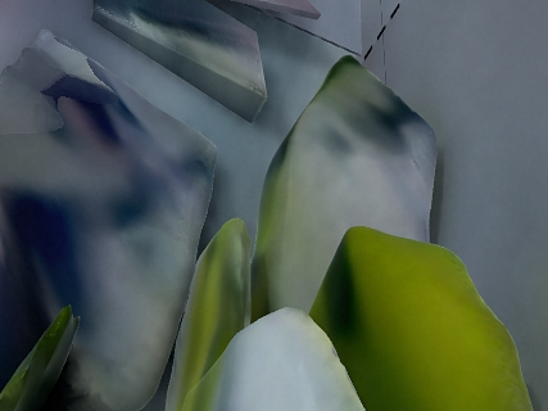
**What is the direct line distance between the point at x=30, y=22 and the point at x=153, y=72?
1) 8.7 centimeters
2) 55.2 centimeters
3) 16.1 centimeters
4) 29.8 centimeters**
1)

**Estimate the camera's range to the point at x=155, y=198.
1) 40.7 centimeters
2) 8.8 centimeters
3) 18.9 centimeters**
1)

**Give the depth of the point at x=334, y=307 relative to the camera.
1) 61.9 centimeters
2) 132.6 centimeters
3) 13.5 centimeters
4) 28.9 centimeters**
4)

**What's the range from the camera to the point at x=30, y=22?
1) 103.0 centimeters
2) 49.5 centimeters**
2)

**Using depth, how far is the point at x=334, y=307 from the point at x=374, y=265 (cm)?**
2.4 centimeters

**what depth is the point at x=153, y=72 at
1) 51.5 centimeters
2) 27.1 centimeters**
1)

